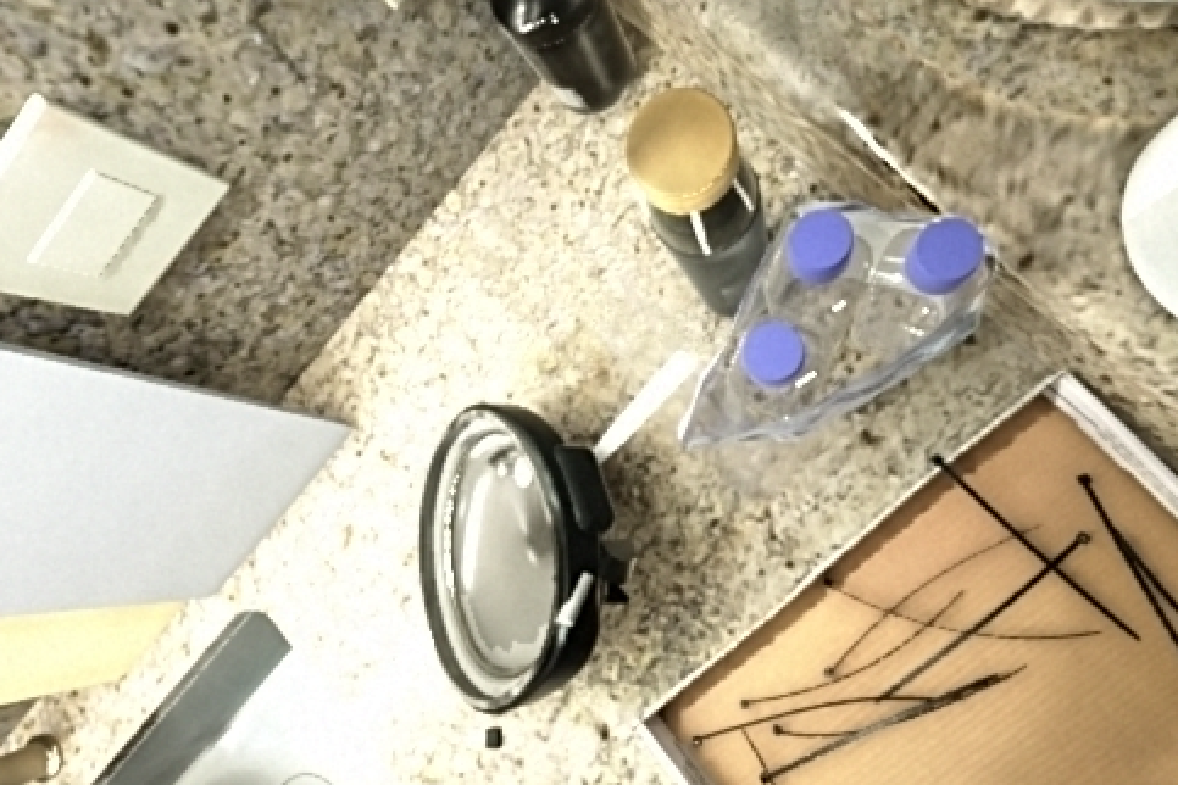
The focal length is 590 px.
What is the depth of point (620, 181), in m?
0.51
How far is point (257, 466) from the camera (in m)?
0.51
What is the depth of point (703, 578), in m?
0.48
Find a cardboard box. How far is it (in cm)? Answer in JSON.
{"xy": [1067, 735], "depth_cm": 42.4}
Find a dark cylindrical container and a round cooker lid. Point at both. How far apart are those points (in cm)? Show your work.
Dark cylindrical container: at (591, 64), depth ≈ 45.3 cm
Round cooker lid: at (484, 591), depth ≈ 48.6 cm
Difference in the image plane ≈ 42.7 cm
Depth difference = 48.6 − 45.3 = 3.3 cm
Distance = √(difference in the image plane² + depth difference²) = √(42.7² + 3.3²) = 42.8 cm
